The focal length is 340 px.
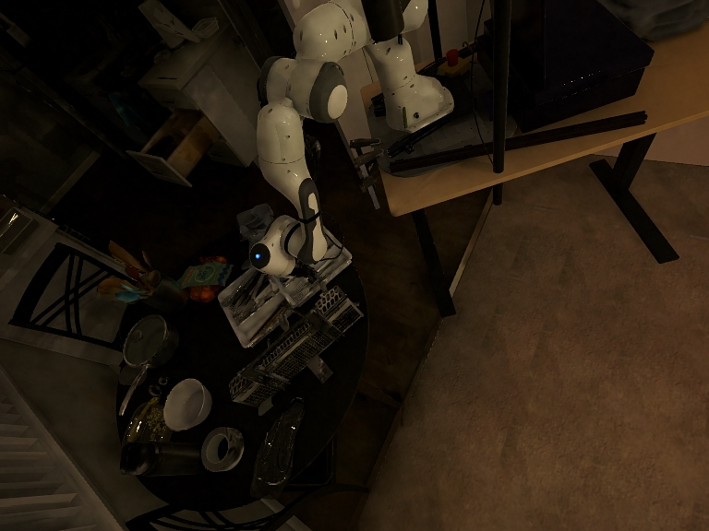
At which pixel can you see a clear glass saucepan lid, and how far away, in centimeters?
(150, 336), 129.6 centimeters

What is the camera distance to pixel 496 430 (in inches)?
58.96

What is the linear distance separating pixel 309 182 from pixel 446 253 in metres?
1.32

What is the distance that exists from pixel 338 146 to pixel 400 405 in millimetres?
1998

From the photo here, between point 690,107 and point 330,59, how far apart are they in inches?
36.78

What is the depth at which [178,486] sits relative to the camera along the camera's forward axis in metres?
1.09

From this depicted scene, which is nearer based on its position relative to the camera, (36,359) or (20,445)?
(20,445)

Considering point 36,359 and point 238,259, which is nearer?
point 238,259

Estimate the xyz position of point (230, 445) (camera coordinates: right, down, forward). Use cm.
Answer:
(-37.7, 54.8, 104.6)

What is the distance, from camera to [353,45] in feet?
2.58

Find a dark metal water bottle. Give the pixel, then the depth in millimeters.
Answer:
[173, 454], 977 millimeters

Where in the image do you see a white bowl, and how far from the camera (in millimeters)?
(188, 403), 1214 millimeters

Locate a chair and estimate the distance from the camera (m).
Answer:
[30, 304], 1.681 m

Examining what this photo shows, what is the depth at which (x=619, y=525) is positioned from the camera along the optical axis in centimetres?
123.9

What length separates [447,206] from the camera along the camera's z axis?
7.015ft

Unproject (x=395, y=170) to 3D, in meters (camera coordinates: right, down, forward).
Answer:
(0.132, -0.307, 1.105)

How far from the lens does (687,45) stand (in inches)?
38.81

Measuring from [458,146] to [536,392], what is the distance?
1135 millimetres

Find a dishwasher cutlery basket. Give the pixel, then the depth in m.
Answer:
(265, 375), 1.035 m

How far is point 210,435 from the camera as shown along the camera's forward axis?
1.08 metres

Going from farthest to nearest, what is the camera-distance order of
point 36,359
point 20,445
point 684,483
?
point 36,359 → point 684,483 → point 20,445

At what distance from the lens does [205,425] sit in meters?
1.16
